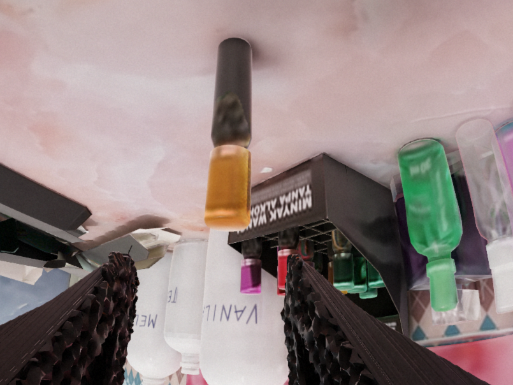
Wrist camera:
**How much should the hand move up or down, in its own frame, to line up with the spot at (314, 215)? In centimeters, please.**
down: 6.2 centimeters

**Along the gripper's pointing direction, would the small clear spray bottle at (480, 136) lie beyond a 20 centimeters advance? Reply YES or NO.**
NO

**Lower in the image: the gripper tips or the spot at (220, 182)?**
the gripper tips

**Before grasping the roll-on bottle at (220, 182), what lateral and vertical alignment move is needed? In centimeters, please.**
right: 0.3 centimeters, up: 0.9 centimeters

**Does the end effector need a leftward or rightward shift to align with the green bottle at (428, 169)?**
right

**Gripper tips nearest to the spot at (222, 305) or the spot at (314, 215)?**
the spot at (314, 215)

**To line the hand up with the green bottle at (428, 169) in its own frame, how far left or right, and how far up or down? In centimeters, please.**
right: 13.8 centimeters, down: 2.4 centimeters

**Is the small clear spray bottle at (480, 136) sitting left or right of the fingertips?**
right

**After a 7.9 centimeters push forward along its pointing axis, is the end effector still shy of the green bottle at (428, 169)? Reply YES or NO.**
YES

